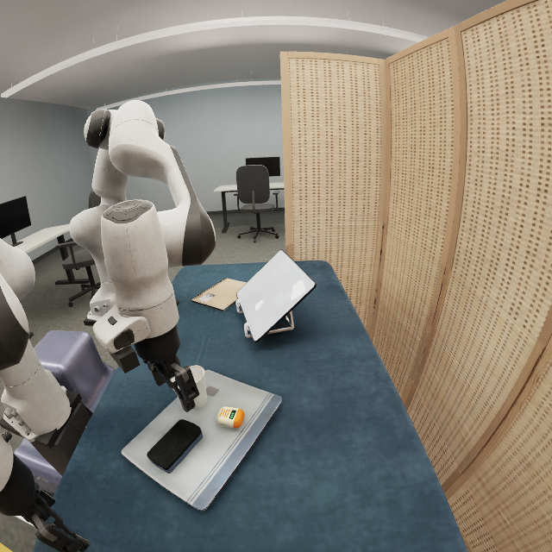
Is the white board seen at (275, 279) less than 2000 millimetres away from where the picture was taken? yes
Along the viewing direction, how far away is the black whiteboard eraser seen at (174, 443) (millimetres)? 430 millimetres
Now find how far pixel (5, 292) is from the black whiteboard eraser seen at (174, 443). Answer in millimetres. 384 millimetres
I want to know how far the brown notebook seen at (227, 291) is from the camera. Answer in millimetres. 1060 millimetres
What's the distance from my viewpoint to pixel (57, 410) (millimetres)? 448 millimetres
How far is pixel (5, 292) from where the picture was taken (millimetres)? 194 millimetres
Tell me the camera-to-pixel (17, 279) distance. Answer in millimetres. 375 millimetres
